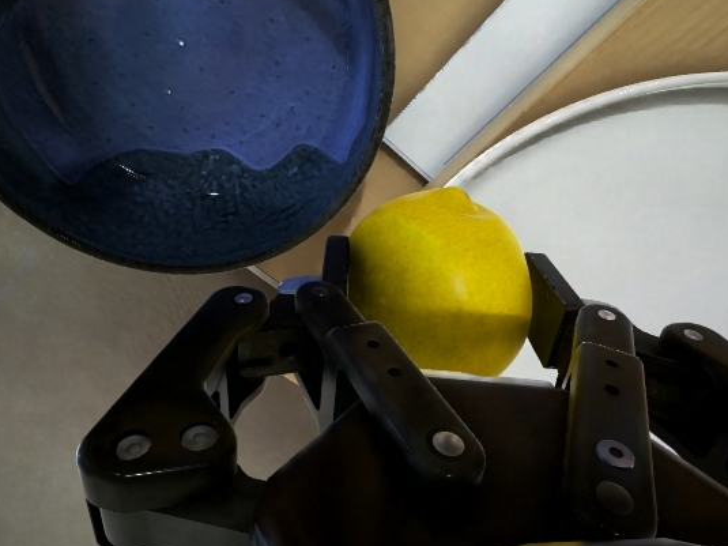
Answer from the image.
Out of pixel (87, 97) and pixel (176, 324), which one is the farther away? pixel (176, 324)
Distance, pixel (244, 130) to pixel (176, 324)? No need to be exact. around 22 cm
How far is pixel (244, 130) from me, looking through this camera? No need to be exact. around 24 cm
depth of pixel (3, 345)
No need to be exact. around 29 cm
